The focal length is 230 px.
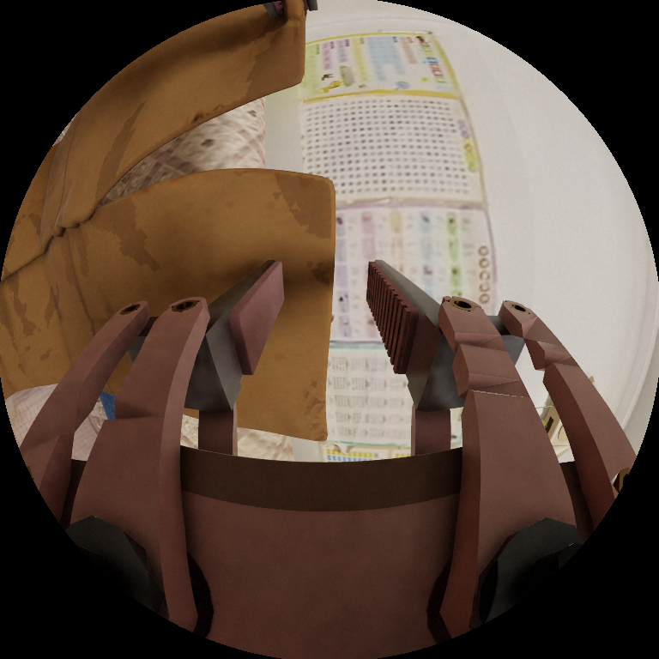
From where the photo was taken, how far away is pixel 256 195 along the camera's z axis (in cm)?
10.4

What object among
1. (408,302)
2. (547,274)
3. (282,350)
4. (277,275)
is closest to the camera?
(408,302)

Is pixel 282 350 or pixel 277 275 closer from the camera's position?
pixel 277 275

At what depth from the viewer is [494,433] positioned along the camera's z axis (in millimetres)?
16

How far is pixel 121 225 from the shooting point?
0.357ft

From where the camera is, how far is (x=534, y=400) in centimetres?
51.9

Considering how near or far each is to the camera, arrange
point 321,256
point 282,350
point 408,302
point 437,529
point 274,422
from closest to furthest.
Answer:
1. point 437,529
2. point 408,302
3. point 321,256
4. point 282,350
5. point 274,422

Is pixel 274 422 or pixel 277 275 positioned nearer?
pixel 277 275

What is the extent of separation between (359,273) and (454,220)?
28.2 cm

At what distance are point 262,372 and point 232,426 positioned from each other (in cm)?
11.7

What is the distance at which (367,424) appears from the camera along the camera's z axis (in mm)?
674

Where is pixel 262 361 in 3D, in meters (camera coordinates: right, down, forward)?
(-0.048, 0.023, 0.158)

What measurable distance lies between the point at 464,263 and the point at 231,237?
54.9 cm

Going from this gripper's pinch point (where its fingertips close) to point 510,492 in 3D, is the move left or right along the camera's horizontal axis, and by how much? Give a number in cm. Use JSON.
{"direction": "right", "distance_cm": 1.6}

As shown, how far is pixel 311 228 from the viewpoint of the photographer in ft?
0.38

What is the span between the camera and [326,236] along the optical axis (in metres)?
0.12

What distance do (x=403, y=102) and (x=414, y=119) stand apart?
2.77 inches

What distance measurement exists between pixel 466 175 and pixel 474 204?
0.08 m

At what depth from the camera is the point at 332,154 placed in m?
0.48

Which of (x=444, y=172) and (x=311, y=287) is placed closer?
(x=311, y=287)

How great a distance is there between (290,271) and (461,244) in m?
0.52

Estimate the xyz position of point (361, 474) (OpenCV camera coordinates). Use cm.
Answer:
(0.3, 1.3, 1.8)

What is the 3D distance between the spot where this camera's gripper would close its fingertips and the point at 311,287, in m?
0.03

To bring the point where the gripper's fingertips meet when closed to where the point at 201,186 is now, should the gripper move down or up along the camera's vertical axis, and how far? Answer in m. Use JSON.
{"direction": "up", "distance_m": 0.060}

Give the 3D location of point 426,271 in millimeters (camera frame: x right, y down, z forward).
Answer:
(238, -142, 515)

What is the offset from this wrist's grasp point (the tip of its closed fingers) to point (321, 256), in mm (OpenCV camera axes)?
(-3, -18, 19)

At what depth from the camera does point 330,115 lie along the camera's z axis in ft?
1.44
